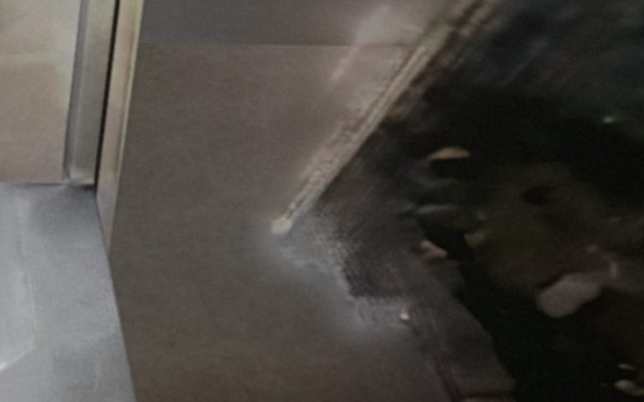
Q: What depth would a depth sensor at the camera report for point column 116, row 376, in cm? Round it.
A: 149 centimeters
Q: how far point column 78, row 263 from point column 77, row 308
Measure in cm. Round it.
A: 7 centimeters
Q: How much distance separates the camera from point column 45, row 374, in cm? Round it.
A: 147 centimeters
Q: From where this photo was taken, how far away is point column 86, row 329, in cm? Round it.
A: 153 centimeters
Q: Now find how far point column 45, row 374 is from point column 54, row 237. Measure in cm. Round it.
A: 22 centimeters
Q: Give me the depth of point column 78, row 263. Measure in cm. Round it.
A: 161 centimeters
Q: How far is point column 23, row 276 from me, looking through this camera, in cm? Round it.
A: 157 centimeters
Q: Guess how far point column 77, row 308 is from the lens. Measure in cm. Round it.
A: 155 centimeters
